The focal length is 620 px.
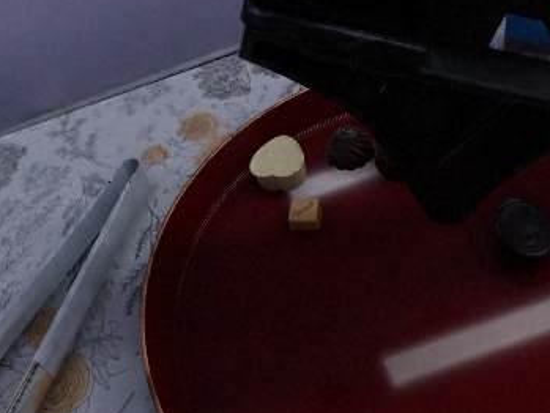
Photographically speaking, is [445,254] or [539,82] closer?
[539,82]

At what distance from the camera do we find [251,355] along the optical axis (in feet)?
1.057

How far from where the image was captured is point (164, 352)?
0.323 meters

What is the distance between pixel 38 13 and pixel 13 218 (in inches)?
7.52

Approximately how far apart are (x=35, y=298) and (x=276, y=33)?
0.268m

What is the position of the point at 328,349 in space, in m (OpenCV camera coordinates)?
(0.026, 0.071, 0.316)

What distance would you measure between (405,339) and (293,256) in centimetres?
7.8

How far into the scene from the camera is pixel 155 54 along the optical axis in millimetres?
569

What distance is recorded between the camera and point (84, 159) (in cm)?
45.5

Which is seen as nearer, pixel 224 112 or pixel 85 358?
pixel 85 358

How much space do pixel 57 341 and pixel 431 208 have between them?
0.213 metres

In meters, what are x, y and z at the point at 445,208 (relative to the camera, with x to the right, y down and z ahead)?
(0.063, 0.001, 0.237)

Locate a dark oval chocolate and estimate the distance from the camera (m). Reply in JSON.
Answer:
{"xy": [528, 226], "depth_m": 0.321}

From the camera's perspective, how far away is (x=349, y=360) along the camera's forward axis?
0.310 m

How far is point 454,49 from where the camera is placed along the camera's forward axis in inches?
6.95

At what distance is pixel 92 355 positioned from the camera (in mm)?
346

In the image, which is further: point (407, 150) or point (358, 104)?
point (407, 150)

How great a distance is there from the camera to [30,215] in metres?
0.429
